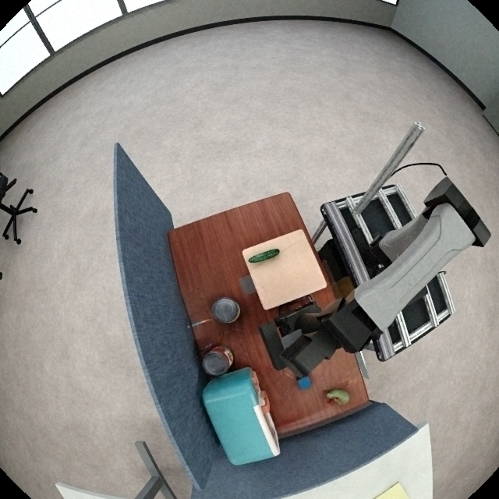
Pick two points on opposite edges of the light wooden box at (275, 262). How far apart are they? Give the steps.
Actual span ≈ 15.1 cm
Opposite edges: (267, 241), (290, 301)
Span in pixels = √((290 - 267)² + (301 - 241)²) = 64 px
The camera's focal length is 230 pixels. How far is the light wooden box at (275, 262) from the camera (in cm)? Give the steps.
Depth = focal length · actual span / span in pixels = 230 · 15.1 / 64 = 54.3 cm
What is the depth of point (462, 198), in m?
0.191
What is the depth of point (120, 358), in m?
1.177
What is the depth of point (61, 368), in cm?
113.9
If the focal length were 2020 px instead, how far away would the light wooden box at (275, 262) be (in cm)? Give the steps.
Depth = focal length · actual span / span in pixels = 2020 · 15.1 / 64 = 476.6 cm
